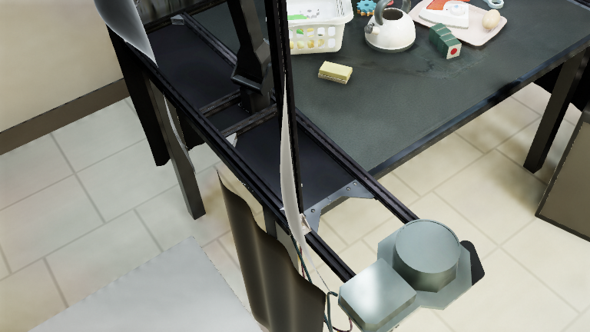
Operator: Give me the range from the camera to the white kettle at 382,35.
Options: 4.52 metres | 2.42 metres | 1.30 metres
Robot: 1.30 metres
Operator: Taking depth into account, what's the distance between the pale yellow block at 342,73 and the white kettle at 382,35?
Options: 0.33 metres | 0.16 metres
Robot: 0.16 metres
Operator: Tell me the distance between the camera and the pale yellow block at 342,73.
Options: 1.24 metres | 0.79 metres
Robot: 1.24 metres
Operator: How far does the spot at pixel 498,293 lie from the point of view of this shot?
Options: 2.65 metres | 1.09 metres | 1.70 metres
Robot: 1.70 metres
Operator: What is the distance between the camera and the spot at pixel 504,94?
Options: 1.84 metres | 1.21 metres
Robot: 1.21 metres
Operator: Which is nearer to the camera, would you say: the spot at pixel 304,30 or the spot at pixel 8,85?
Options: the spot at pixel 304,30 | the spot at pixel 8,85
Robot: the spot at pixel 304,30
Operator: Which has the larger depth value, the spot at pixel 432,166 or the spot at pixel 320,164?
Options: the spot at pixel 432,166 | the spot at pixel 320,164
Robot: the spot at pixel 432,166
